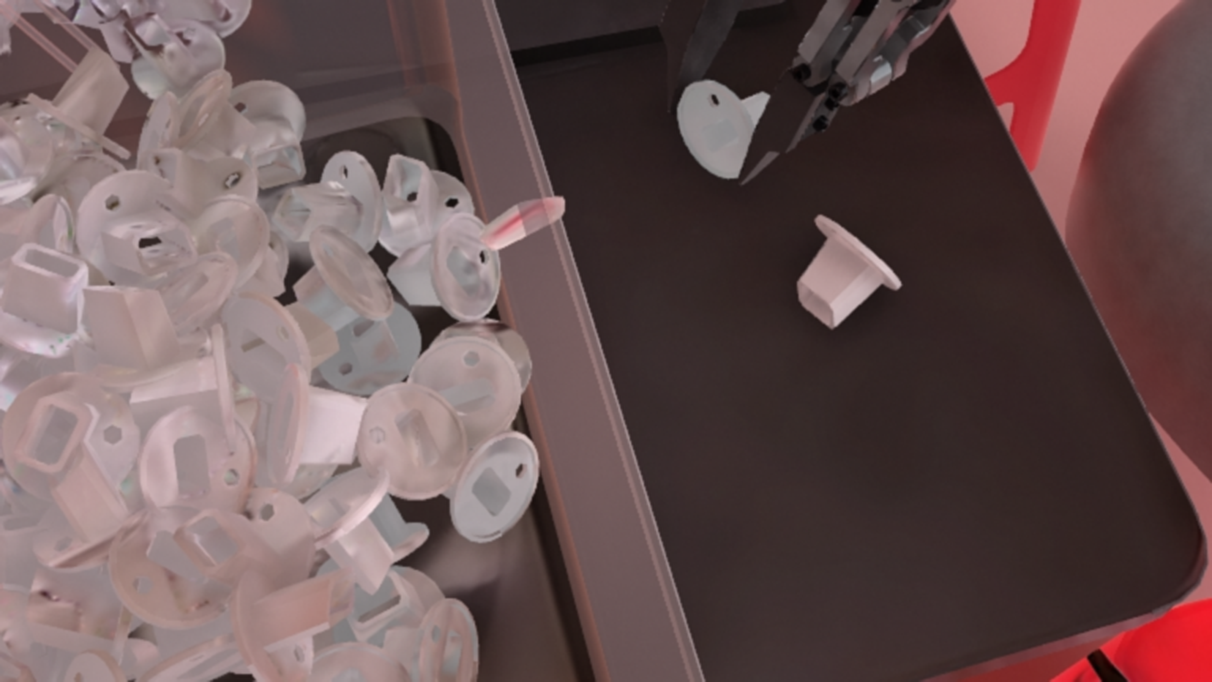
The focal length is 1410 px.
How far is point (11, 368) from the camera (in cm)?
37.7
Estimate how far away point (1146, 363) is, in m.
1.110
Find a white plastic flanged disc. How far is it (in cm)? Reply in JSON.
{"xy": [826, 284], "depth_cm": 43.9}
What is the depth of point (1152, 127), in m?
1.057
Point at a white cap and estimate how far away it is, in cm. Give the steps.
Pixel: (482, 474)
Edge pixels: (462, 535), (524, 435)
Apparent size = sqrt((524 - 462)**2 + (535 - 435)**2) = 118 px
Physical size ~ 3.3 cm
Depth = focal length * physical size / apparent size = 1410 * 3.3 / 118 = 39.4 cm
